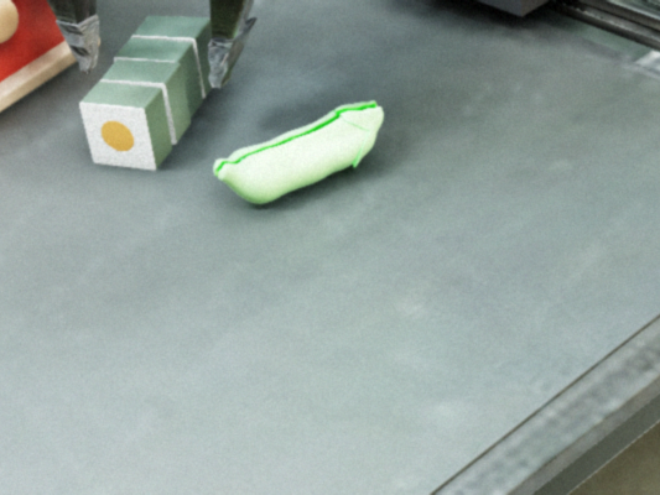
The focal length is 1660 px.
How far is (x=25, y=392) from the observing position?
0.721m

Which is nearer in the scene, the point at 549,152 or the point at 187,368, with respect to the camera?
the point at 187,368

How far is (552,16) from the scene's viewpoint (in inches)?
37.01

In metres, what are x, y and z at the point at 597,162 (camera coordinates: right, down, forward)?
(0.131, -0.042, 0.813)

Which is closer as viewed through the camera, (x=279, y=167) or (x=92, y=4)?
(x=279, y=167)

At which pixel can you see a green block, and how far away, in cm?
(172, 98), 86.0 cm

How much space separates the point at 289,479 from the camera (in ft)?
2.158

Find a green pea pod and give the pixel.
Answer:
[295,166]

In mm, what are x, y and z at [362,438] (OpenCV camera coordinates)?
(13, 77, 672)

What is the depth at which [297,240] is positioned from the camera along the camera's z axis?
790 millimetres

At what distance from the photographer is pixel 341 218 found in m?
0.800

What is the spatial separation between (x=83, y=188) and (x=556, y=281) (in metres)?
0.255

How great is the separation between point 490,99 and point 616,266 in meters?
0.161

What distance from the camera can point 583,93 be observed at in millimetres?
867

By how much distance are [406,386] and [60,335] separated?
0.165 m

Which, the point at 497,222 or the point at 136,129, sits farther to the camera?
the point at 136,129

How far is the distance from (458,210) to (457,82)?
0.397 ft

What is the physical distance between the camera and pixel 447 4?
96.6cm

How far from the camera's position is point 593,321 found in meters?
0.715
